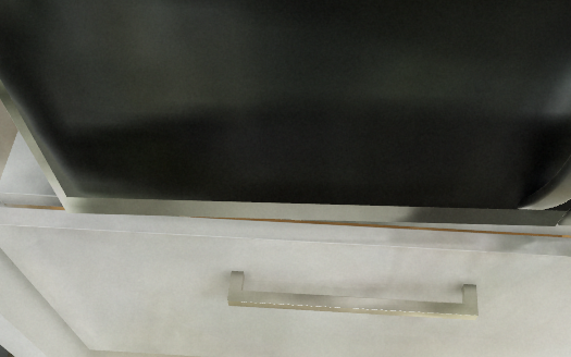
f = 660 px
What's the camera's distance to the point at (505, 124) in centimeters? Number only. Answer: 42.6
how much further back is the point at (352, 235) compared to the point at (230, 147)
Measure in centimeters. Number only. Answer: 11.8
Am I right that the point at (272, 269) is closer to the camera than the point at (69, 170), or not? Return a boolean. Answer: false
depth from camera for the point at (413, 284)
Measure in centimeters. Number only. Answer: 63.1
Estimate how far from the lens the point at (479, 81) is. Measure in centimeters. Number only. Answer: 39.2
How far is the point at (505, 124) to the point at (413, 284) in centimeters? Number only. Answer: 24.8
